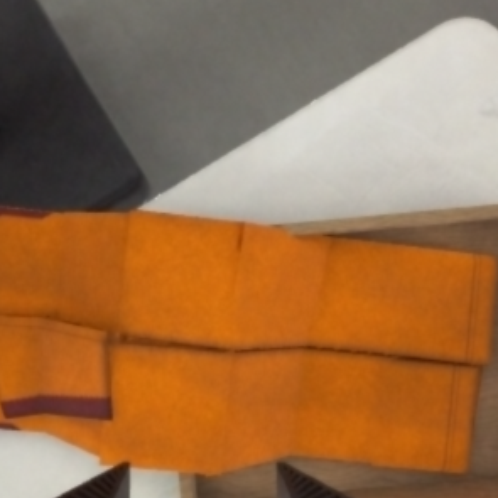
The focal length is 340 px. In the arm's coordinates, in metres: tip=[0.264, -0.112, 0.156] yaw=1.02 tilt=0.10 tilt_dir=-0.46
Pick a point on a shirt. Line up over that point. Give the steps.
Shirt: at (395, 323)
Where the gripper would land: (202, 403)
Offset right in the image ≈ 0.143 m
Offset up in the image ≈ 0.047 m
Image right, in the arm's axes = (cos(yaw), sin(yaw)) = (cos(1.02), sin(1.02)) = (0.523, 0.852)
Image up, in the arm's axes = (-sin(yaw), cos(yaw)) = (-0.852, 0.523)
Move = offset right × image right + offset up × image up = 0.143 × (0.523, 0.852) + 0.047 × (-0.852, 0.523) = (0.035, 0.146) m
New position = tip + move = (0.264, -0.112) + (0.035, 0.146) = (0.299, 0.034) m
Distance to move = √(0.035² + 0.146²) = 0.150 m
Lined up before the move (within 0.02 m)? 0.150 ≥ 0.02, so no
